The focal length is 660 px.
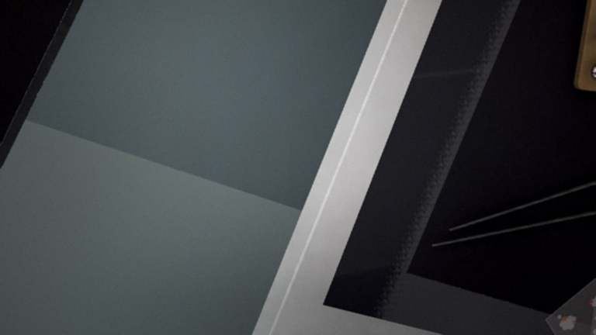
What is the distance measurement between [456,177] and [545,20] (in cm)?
9.3

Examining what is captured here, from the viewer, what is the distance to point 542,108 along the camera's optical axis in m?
0.350

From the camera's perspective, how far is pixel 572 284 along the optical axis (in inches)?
14.98

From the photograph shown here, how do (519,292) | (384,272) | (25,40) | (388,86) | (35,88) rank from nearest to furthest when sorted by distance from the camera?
(388,86), (384,272), (519,292), (25,40), (35,88)

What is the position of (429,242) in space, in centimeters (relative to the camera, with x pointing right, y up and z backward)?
(7.0, -4.0, -35.1)

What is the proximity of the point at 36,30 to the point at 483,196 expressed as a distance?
0.445 m

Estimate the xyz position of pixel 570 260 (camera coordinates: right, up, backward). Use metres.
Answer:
(0.155, -0.053, -0.377)

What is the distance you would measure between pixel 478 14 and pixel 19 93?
0.449 m

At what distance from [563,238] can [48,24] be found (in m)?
0.477

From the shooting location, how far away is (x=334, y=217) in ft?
1.096

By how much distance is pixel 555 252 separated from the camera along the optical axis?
1.223 feet

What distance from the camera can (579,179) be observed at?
0.366m

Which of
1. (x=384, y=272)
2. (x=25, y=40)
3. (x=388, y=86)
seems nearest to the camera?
(x=388, y=86)

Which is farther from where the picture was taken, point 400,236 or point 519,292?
point 519,292

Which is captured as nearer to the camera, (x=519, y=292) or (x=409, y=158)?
(x=409, y=158)

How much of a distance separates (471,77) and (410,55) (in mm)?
36

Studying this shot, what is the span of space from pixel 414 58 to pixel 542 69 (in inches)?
2.89

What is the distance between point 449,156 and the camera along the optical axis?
0.342 meters

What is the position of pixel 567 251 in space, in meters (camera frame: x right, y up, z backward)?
(0.153, -0.048, -0.375)

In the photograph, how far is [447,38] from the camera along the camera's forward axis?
0.328 meters

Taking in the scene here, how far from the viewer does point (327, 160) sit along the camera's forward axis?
345mm

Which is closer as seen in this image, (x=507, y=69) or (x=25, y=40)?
(x=507, y=69)

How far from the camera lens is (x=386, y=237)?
0.343 metres
